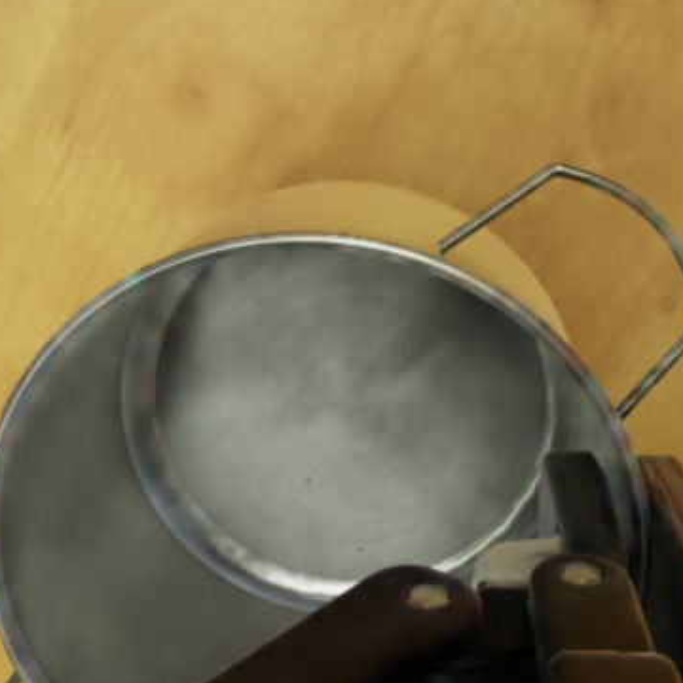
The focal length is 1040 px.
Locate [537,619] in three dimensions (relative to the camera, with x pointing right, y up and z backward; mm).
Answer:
(21, -30, -112)

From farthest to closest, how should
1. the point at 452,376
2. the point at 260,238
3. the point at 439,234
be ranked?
the point at 452,376
the point at 439,234
the point at 260,238

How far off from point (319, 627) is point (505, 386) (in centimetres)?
10.5

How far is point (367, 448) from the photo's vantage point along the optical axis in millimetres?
212

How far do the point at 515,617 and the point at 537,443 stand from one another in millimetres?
90

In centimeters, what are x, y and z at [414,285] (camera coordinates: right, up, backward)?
(1.4, 1.1, -20.2)

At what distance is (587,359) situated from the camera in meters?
0.257

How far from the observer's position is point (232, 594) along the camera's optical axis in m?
0.214

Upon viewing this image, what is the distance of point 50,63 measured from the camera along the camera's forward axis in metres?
0.242

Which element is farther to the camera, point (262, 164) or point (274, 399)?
point (262, 164)

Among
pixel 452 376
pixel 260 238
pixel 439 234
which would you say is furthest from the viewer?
pixel 452 376

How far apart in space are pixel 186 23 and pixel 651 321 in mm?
131

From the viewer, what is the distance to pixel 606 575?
11.9 cm

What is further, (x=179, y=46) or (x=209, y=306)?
(x=179, y=46)

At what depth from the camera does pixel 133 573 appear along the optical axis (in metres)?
0.195

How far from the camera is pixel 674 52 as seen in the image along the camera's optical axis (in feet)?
0.765

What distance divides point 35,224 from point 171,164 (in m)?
0.037

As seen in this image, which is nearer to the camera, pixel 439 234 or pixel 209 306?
pixel 439 234

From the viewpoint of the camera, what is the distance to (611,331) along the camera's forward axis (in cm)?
25.4

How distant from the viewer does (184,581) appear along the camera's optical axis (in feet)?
0.681

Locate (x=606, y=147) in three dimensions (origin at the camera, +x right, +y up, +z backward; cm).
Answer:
(6.2, 4.5, -24.1)

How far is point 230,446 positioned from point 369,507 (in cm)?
3.1

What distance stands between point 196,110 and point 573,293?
100 mm
